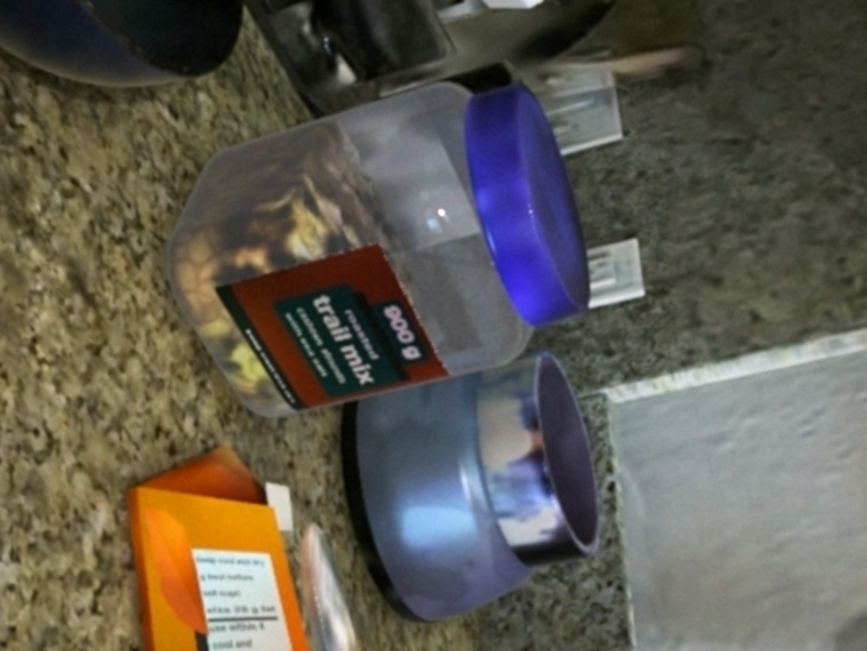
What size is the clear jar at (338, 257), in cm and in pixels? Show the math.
Actual span ≈ 14.5 cm
Endpoints: (176, 301), (480, 220)
Span in the image = √((480 − 176)² + (301 − 220)²) = 315 px
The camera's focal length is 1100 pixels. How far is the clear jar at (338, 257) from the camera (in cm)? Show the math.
Depth = focal length × actual span ÷ span in the image = 1100 × 14.5 ÷ 315 = 50.6 cm
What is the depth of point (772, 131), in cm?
102.4
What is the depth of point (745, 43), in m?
1.135
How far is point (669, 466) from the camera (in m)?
0.834
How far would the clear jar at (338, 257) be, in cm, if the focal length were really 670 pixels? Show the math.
Depth = focal length × actual span ÷ span in the image = 670 × 14.5 ÷ 315 = 30.8 cm
